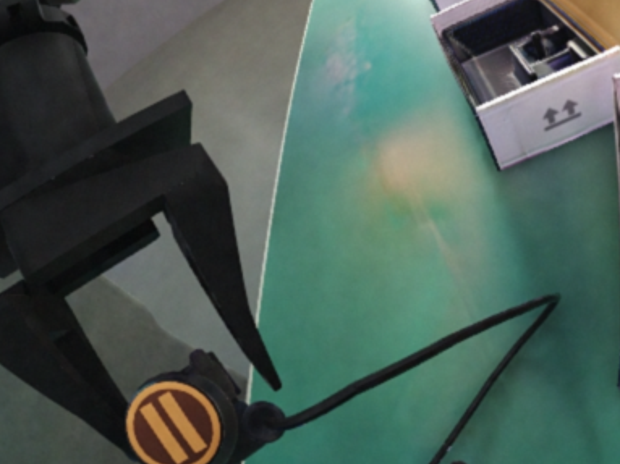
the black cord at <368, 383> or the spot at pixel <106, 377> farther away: The spot at pixel <106, 377>
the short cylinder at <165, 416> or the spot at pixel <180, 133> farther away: The spot at pixel <180, 133>
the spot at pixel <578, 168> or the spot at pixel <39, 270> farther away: The spot at pixel <578, 168>
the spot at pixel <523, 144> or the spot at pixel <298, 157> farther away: The spot at pixel <298, 157>
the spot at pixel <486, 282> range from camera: 255 mm
